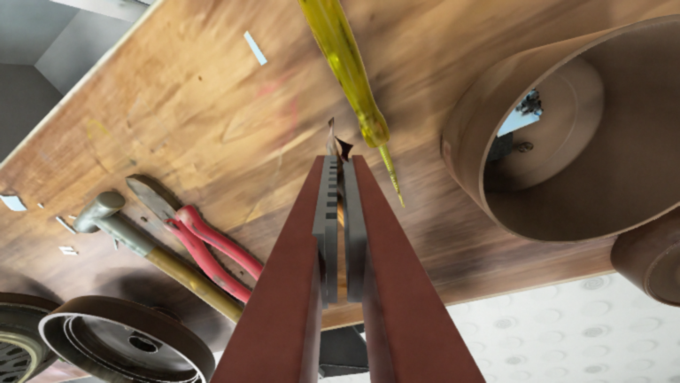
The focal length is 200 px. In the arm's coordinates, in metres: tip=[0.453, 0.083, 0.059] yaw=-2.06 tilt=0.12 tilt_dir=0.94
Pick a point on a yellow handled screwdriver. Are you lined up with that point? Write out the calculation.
Yellow handled screwdriver: at (342, 50)
Where the gripper would land: (352, 131)
Offset right in the image ≈ -0.006 m
Offset up in the image ≈ 0.048 m
Image right, in the arm's axes = (cos(yaw), sin(yaw)) = (cos(-2.06), sin(-2.06)) = (-0.470, -0.883)
Image up, in the arm's axes = (-sin(yaw), cos(yaw)) = (0.883, -0.470)
Move = offset right × image right + offset up × image up = -0.006 × (-0.470, -0.883) + 0.048 × (0.883, -0.470) = (0.045, -0.017) m
New position = tip + move = (0.453, 0.083) + (0.045, -0.017) = (0.498, 0.066) m
Distance to move = √(0.045² + (-0.017)²) = 0.048 m
Lined up (within 0.02 m)? 0.048 ≥ 0.02, so no
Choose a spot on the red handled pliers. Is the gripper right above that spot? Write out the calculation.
Red handled pliers: at (172, 214)
Where the gripper would land: (352, 131)
Offset right in the image ≈ -0.172 m
Offset up in the image ≈ -0.080 m
Image right, in the arm's axes = (cos(yaw), sin(yaw)) = (cos(-2.06), sin(-2.06)) = (-0.470, -0.883)
Image up, in the arm's axes = (-sin(yaw), cos(yaw)) = (0.883, -0.470)
Move = offset right × image right + offset up × image up = -0.172 × (-0.470, -0.883) + (-0.080) × (0.883, -0.470) = (0.010, 0.189) m
New position = tip + move = (0.453, 0.083) + (0.010, 0.189) = (0.463, 0.272) m
Distance to move = √(0.010² + 0.189²) = 0.189 m
Lined up (within 0.02 m)? 0.189 ≥ 0.02, so no
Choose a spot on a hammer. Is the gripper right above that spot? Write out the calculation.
Hammer: at (103, 208)
Where the gripper would land: (352, 131)
Offset right in the image ≈ -0.232 m
Offset up in the image ≈ -0.073 m
Image right, in the arm's axes = (cos(yaw), sin(yaw)) = (cos(-2.06), sin(-2.06)) = (-0.470, -0.883)
Image up, in the arm's axes = (-sin(yaw), cos(yaw)) = (0.883, -0.470)
Move = offset right × image right + offset up × image up = -0.232 × (-0.470, -0.883) + (-0.073) × (0.883, -0.470) = (0.045, 0.239) m
New position = tip + move = (0.453, 0.083) + (0.045, 0.239) = (0.498, 0.322) m
Distance to move = √(0.045² + 0.239²) = 0.243 m
Lined up (within 0.02 m)? 0.243 ≥ 0.02, so no
